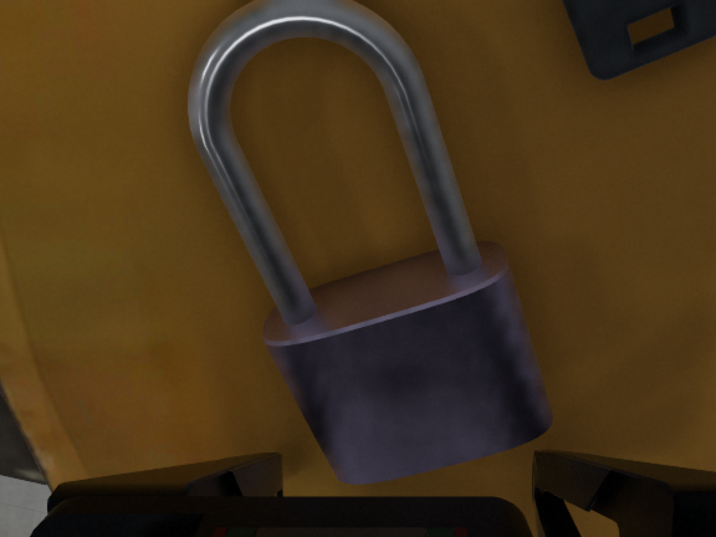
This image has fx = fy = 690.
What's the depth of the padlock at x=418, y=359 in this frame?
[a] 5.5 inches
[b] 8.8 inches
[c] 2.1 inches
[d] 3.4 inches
a
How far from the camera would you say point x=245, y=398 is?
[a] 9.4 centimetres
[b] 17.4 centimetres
b
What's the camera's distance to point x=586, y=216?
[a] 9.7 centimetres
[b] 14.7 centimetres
b
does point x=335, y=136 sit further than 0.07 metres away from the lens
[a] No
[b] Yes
b
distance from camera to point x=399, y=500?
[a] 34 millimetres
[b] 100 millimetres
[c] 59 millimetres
b
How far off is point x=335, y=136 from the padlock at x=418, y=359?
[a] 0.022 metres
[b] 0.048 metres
b
